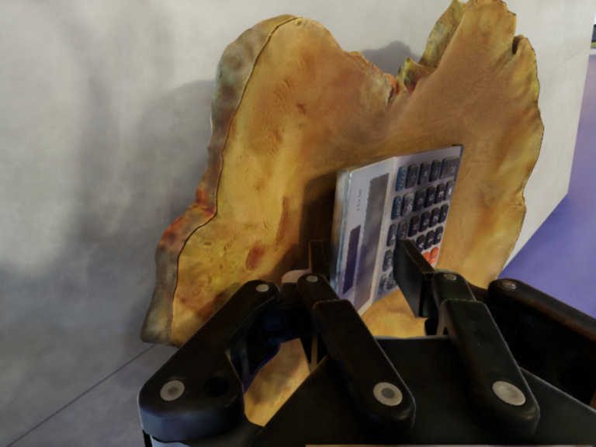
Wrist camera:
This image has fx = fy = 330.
### I need the approach-axis distance from the fingertips to point (492, 120). Roughly is fine.
4 inches

### Forward distance along the gripper's axis, fingertips to point (566, 60)? Roughly is fine.
11 inches

### Point (566, 60) is the target. How far do I shift sideways and vertically to align? Roughly is fine.
Right: 11 inches, up: 5 inches

### Point (492, 120): lateral and vertical shift needed to align the TCP? Roughly is fine.
Right: 4 inches, up: 3 inches

